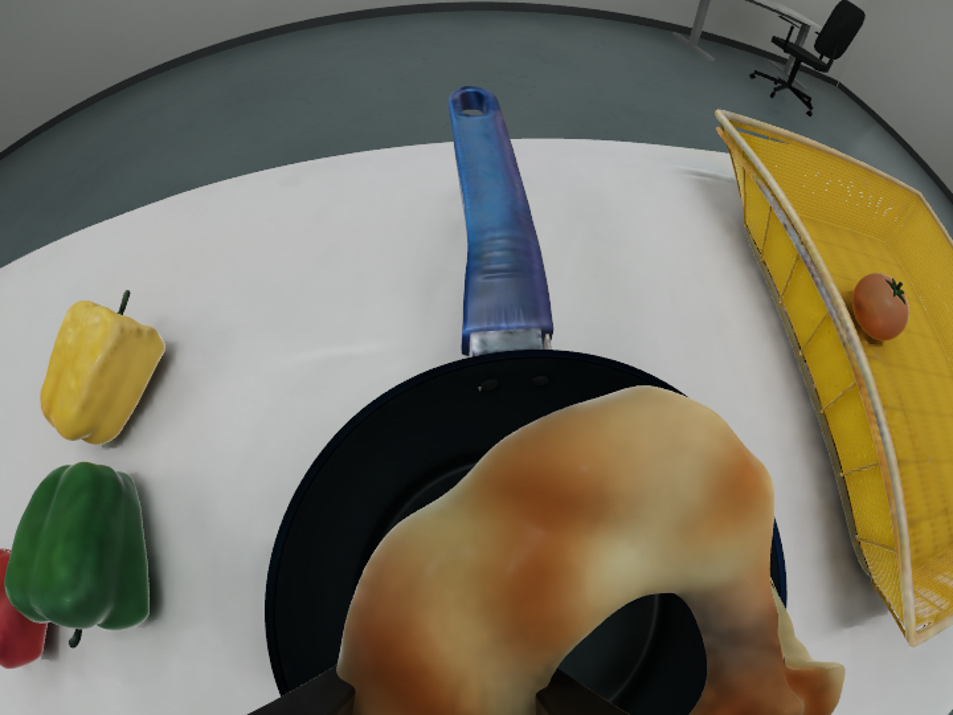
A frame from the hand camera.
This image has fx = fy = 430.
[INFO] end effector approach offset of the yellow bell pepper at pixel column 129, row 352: 133mm
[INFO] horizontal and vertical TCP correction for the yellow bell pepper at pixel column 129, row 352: 191mm left, 80mm up
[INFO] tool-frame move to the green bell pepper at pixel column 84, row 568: 163mm left, 24mm down, 63mm forward
